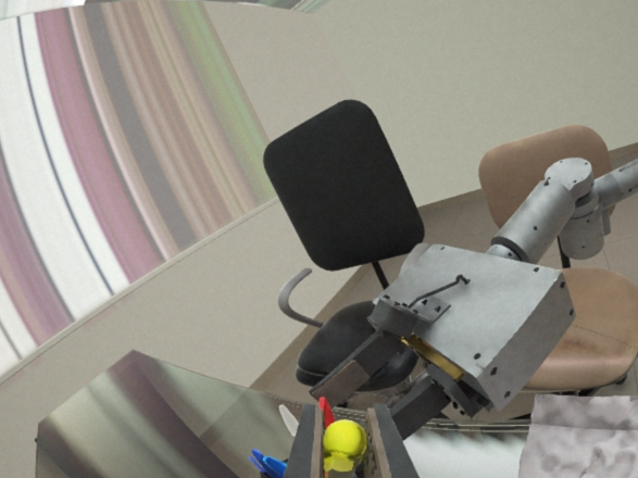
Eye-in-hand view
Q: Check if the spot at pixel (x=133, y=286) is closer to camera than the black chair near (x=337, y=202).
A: no
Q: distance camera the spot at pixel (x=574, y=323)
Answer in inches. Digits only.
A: 20.1
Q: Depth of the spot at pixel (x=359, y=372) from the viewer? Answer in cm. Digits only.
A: 24.9
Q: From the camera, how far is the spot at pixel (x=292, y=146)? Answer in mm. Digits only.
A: 1058
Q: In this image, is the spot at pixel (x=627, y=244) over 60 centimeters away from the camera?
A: yes
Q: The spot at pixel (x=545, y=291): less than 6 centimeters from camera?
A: no
